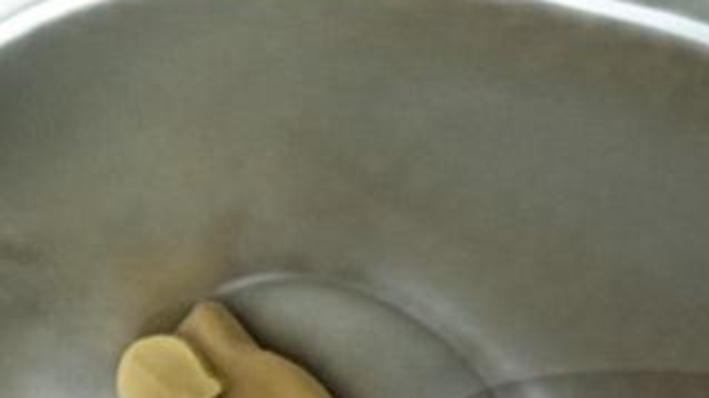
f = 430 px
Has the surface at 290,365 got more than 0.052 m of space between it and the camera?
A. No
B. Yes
B

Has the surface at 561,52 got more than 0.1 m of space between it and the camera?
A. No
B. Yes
A

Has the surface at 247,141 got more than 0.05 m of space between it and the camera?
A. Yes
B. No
A

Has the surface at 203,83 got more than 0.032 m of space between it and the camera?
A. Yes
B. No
A

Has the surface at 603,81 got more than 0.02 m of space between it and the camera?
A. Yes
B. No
A

